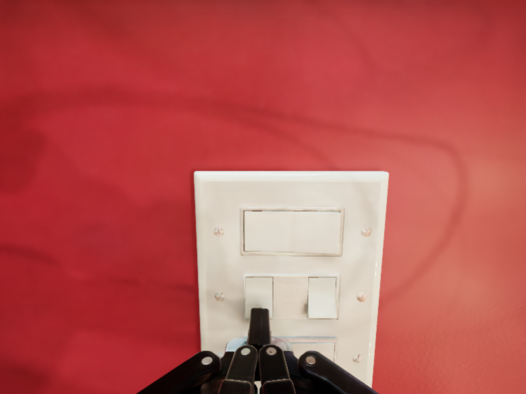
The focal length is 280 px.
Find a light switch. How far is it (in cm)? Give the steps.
Position in the image: (275, 231)
Edge pixels: (244, 231), (339, 232)
Apparent span = sqrt((339 - 244)**2 + (232 - 231)**2) = 95 px
True span ~ 6.0 cm
Depth = focal length * true span / apparent span = 280 * 6.0 / 95 = 17.7 cm
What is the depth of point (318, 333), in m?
0.190
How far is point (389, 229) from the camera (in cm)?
18.6
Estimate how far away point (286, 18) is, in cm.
16.3
